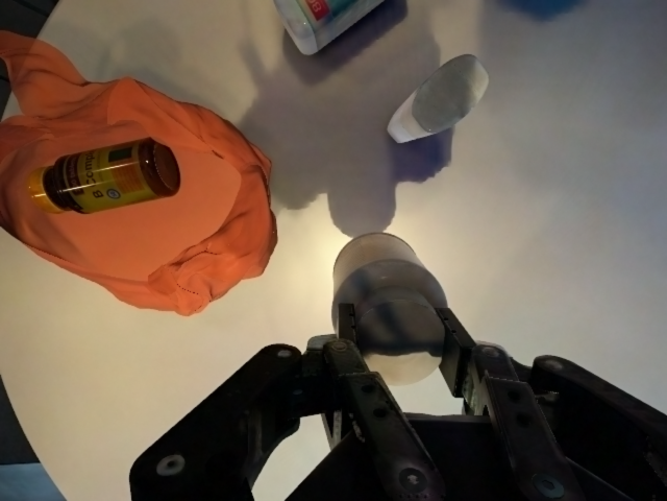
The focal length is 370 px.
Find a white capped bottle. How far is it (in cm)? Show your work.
Location: (372, 254)
Edges: (333, 286), (425, 266)
Apparent size = √((425 − 333)² + (286 − 266)²) = 94 px
Actual size ≈ 4.8 cm
Depth = focal length × actual size / apparent size = 370 × 4.8 / 94 = 18.9 cm
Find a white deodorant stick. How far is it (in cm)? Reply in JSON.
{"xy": [403, 135], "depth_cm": 26.9}
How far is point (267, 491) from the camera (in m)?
0.413
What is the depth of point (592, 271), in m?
0.345
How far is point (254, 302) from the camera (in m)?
0.360
